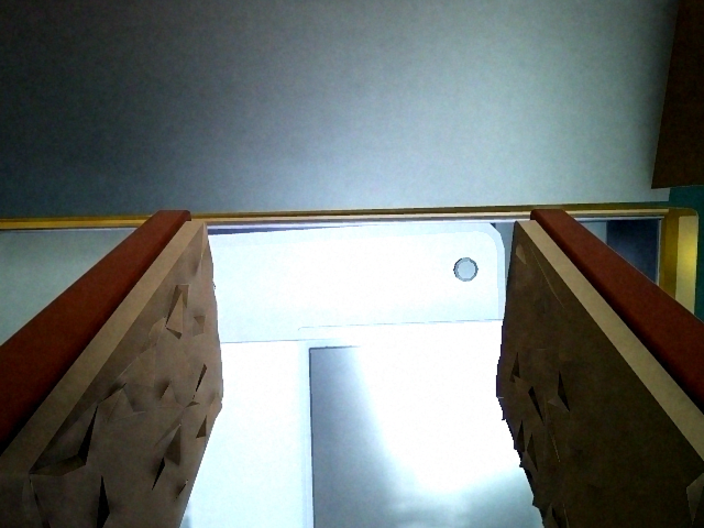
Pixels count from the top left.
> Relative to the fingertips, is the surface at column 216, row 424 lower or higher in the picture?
The surface at column 216, row 424 is lower in the picture.
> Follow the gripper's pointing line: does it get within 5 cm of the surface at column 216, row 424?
No
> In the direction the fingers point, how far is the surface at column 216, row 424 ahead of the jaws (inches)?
The gripper's remaining advance to be level with the surface at column 216, row 424 is 2.6 in.
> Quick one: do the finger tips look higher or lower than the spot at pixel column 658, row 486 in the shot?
In the shot, the finger tips appear higher than the spot at pixel column 658, row 486.
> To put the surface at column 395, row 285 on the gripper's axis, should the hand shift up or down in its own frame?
In the gripper frame, pointing straight at the surface at column 395, row 285 requires the gripper to move down.
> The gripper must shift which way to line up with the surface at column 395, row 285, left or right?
Measured against the claw, the surface at column 395, row 285 lies right.
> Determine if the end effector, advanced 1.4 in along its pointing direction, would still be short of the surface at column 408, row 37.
Yes
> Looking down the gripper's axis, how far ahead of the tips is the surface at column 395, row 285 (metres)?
Counting only the direction the gripper points, the surface at column 395, row 285 is ahead of the jaw tips by 0.098 m.
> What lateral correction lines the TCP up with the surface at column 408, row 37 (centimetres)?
Compared with the fingertips, the surface at column 408, row 37 sits off to the side by 1.1 cm right.
